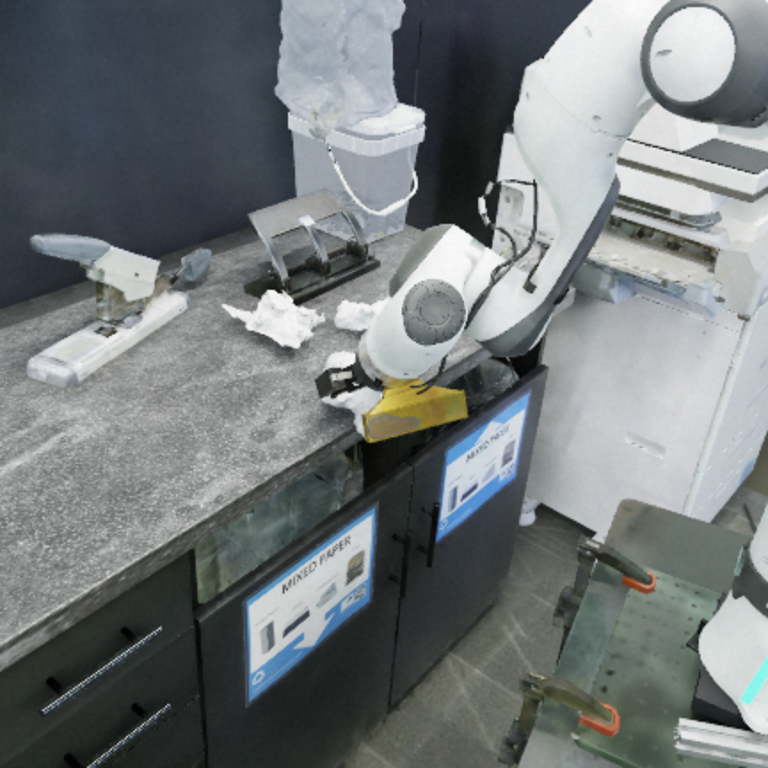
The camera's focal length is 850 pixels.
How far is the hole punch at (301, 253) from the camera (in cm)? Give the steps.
Real size ≈ 17.8 cm
Endpoints: (278, 204), (321, 294)
Apparent size = √((321 − 278)² + (294 − 204)²) = 100 px
Depth = focal length × real size ÷ apparent size = 850 × 17.8 ÷ 100 = 151.3 cm
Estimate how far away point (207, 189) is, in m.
1.64
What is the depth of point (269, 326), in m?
1.35
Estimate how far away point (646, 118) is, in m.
1.78
